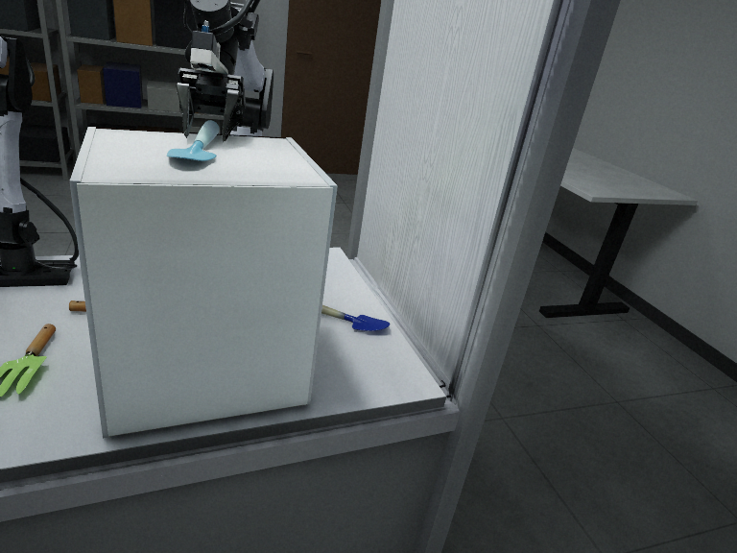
> Work out how far the green hand fork at (31, 359) is from the camera's viewpoint.
A) 504mm
B) 860mm
B)
> Give me the range from the camera to the light blue trowel at (192, 152).
A) 164mm
B) 708mm
C) 340mm
D) 1471mm
B)
> What is the Euclidean distance between the dark blue trowel at (371, 324) and the green hand fork at (31, 359)?
A) 214mm
B) 124mm
C) 371mm
D) 641mm
D)
> How far does the camera sit from the spot at pixel (300, 505)?
A) 4181mm
B) 448mm
C) 1986mm
D) 943mm
D)
> the depth at the dark blue trowel at (371, 324)?
A) 1109mm
B) 617mm
A)
> distance the light blue trowel at (192, 152) and the spot at pixel (599, 478)
A) 1792mm
B) 1007mm
A)
> The spot at pixel (321, 318) is how far from the camera?
A) 1125mm
B) 1972mm
A)
